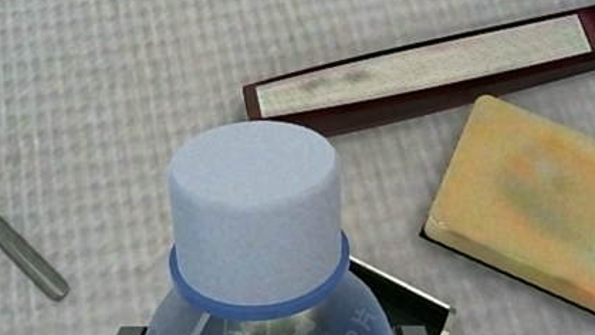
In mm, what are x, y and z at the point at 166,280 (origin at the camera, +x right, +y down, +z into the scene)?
(-63, 54, 364)

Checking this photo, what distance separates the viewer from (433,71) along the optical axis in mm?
376

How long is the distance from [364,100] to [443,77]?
1.76 inches

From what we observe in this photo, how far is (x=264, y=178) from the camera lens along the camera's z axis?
121 mm

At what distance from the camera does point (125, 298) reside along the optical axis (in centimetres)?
36.1

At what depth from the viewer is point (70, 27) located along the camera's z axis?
0.416 meters

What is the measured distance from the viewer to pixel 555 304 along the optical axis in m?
0.354

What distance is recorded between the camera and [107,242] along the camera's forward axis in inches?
14.63

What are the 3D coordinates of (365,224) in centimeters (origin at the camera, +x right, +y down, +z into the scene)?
(3.4, 2.8, 37.1)

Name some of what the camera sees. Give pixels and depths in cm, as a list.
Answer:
- dark red bar (325, 110): 36.3 cm
- yellow sponge (550, 195): 34.1 cm

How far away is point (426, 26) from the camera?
41.1cm

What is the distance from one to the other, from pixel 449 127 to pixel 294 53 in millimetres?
95

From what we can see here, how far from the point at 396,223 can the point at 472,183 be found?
0.046 metres

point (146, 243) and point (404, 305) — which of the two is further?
point (146, 243)

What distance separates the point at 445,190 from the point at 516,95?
0.087 meters

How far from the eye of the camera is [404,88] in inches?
14.60
